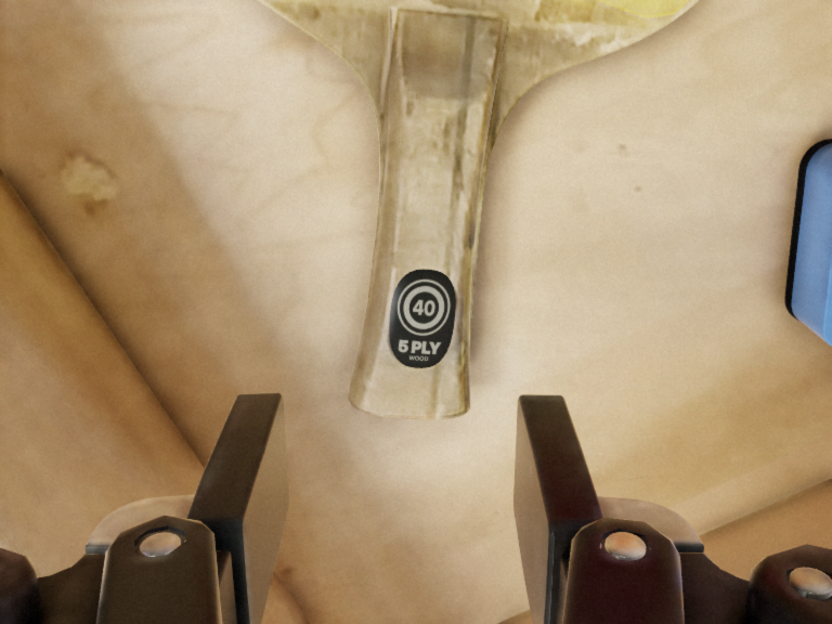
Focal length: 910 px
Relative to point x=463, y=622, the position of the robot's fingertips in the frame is higher.
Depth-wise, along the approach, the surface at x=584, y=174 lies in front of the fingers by 10.8 cm.
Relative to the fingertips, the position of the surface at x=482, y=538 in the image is lower.
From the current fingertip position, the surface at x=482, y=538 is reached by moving 2.3 cm to the right, 9.4 cm down and 10.7 cm forward.
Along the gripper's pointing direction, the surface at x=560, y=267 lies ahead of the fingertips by 10.8 cm.
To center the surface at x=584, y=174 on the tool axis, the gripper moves 4.7 cm to the right and 2.0 cm up.
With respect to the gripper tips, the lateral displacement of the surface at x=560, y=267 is 4.3 cm to the right.
